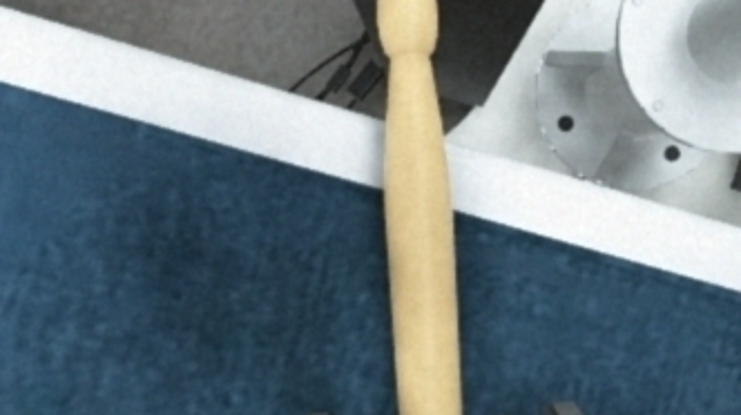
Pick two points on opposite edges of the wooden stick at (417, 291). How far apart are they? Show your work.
Physical span ≈ 1.6 cm
Edges: (390, 293), (454, 289)
Span in pixels = √((454 - 390)² + (293 - 289)²) = 64 px
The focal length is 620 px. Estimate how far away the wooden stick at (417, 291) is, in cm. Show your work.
Depth = focal length · physical span / span in pixels = 620 · 1.6 / 64 = 15.5 cm
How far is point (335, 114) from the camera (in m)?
0.167
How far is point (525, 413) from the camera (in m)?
0.165
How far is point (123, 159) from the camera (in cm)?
16.2
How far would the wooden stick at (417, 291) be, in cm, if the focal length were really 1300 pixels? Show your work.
Depth = focal length · physical span / span in pixels = 1300 · 1.6 / 64 = 32.5 cm
